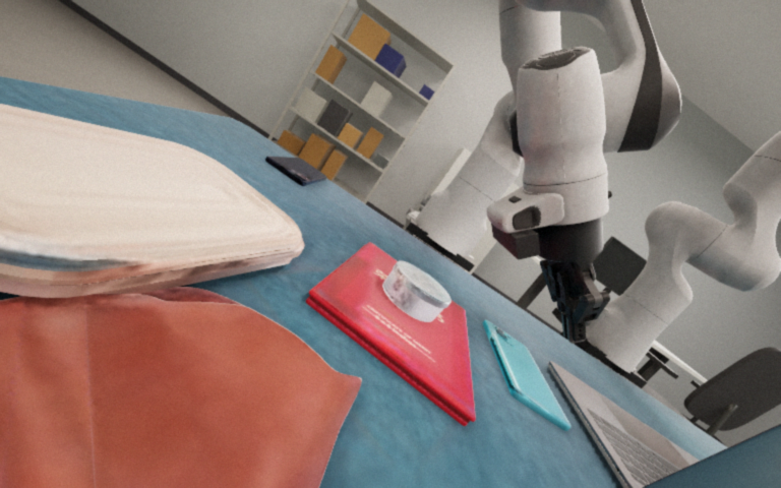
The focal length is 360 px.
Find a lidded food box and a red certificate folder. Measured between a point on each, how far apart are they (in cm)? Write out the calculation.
Lidded food box: at (173, 276), depth: about 18.2 cm
Red certificate folder: at (440, 345), depth: about 33.6 cm
Offset in the image plane: about 17.3 cm
Depth offset = 33.6 - 18.2 = 15.4 cm
Distance = sqrt(offset in the image plane^2 + depth offset^2) = sqrt(17.3^2 + 15.4^2) = 23.2 cm
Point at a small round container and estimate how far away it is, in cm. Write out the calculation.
Position in the image: (420, 307)
Edge pixels: (385, 280), (435, 318)
Span in pixels = sqrt((435 - 385)^2 + (318 - 280)^2) = 63 px
Real span: about 6.2 cm
Distance = focal length * real span / span in pixels = 360 * 6.2 / 63 = 35.4 cm
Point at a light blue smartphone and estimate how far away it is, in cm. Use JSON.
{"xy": [526, 386], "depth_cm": 38.5}
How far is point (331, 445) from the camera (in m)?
0.17
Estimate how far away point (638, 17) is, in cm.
42.3
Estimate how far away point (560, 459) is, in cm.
31.2
